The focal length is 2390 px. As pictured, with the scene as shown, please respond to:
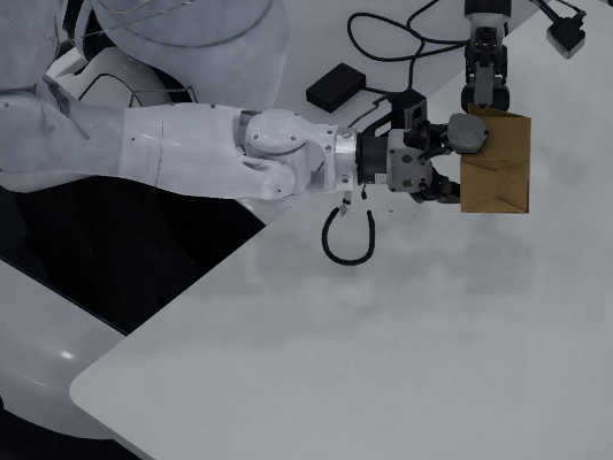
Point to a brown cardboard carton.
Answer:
(508, 140)

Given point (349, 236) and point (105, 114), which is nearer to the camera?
point (105, 114)

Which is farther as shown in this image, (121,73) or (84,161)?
(121,73)

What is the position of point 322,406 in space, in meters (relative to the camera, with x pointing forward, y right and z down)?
(2.829, 0.019, 0.209)

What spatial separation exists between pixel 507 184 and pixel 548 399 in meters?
0.258

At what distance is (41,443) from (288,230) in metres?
0.603

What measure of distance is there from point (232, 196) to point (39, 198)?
70.6 centimetres

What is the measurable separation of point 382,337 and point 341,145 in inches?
9.86

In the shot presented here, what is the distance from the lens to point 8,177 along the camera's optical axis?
3419mm

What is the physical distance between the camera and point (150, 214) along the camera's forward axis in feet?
11.755

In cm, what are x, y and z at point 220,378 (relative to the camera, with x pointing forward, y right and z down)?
(286.7, -10.3, 17.8)

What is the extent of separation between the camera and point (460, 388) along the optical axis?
9.319 feet

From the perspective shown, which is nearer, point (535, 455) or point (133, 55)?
point (535, 455)

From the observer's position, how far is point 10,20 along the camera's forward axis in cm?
269.9

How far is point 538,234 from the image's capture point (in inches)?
119.01

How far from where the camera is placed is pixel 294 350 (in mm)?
2896

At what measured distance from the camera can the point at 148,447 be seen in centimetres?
279.3

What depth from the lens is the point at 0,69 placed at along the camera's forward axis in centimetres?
272.8
